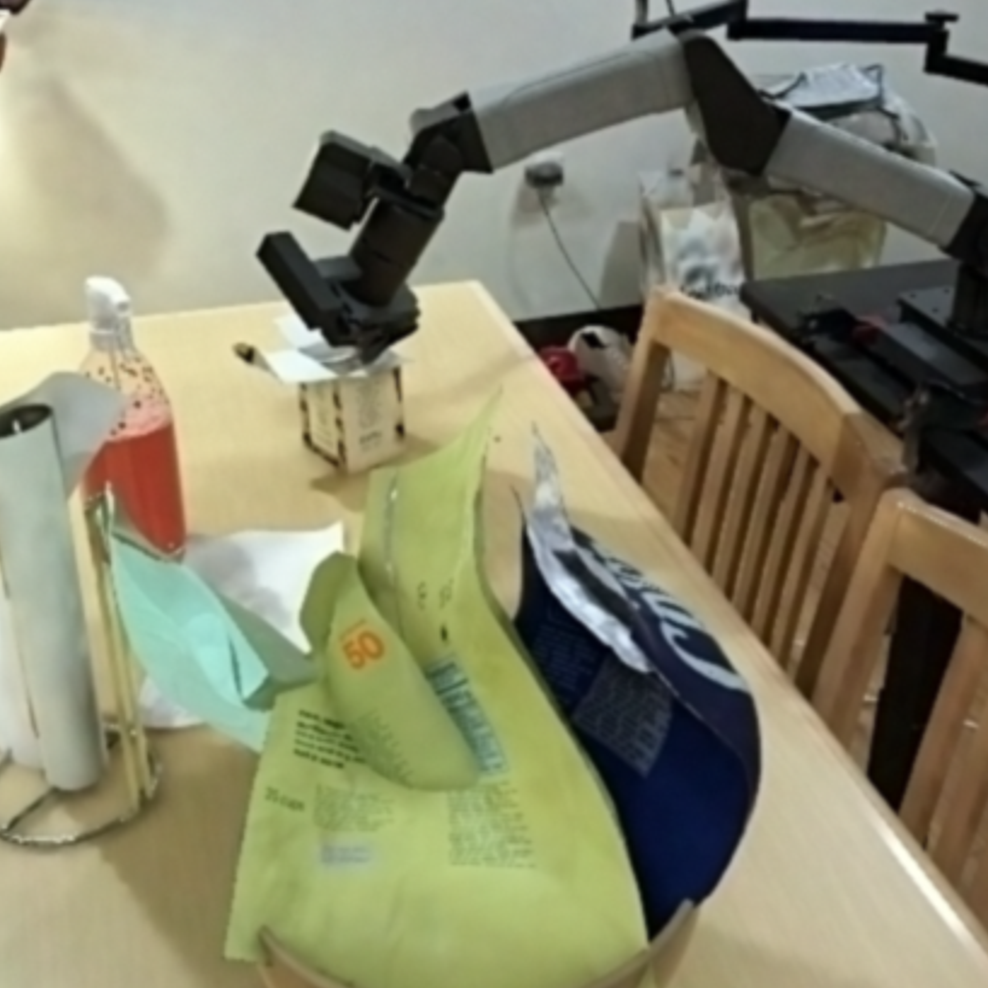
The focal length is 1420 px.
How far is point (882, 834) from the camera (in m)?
0.96
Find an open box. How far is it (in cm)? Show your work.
Position in the image: (349, 411)
Endpoints: (289, 314), (399, 456)
Span in the image = √((399 − 289)² + (456 − 314)²) = 180 px
Actual span ≈ 17.8 cm
Depth = focal length × actual span ÷ span in the image = 1420 × 17.8 ÷ 180 = 140.4 cm
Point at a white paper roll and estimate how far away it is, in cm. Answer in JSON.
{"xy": [71, 416], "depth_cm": 99.6}
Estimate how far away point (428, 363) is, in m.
1.61
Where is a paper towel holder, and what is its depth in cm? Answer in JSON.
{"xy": [90, 503], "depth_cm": 84.3}
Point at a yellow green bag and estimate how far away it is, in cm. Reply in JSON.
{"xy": [390, 776], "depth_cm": 81.9}
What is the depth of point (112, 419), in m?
1.01
